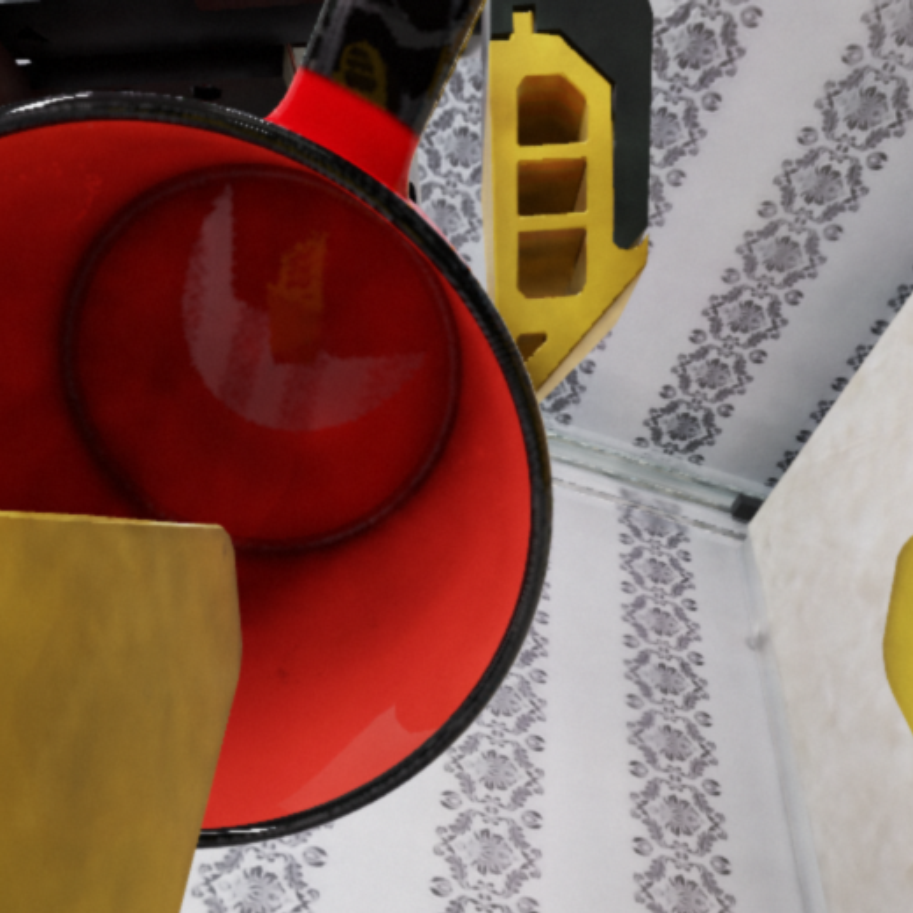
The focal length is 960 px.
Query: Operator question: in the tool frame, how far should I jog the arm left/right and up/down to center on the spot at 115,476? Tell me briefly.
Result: Move 0.075 meters left and 0.017 meters down.
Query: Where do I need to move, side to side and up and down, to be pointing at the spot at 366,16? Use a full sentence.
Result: To center the spot at 366,16 on the tool axis, the gripper moves 0.018 meters left and 0.053 meters up.
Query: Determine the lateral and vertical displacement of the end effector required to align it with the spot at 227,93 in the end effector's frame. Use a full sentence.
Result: To center the spot at 227,93 on the tool axis, the gripper moves 0.056 meters left and 0.054 meters up.
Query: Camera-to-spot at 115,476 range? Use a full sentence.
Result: The distance between the lens and the spot at 115,476 is 0.186 meters.
